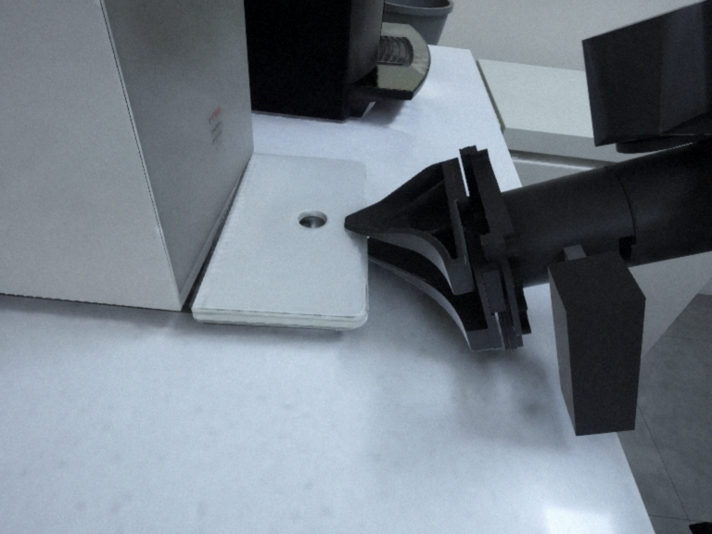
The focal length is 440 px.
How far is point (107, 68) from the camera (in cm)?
16.0
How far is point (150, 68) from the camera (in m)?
0.18
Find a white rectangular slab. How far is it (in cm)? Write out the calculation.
Location: (264, 256)
Edge pixels: (216, 238), (367, 244)
Size in pixels = √((367 − 216)² + (244 − 238)²) = 151 px
Physical size ≈ 9.9 cm
Distance from the camera = focal length × physical size ÷ size in pixels = 440 × 9.9 ÷ 151 = 28.8 cm
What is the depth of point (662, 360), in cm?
139.7
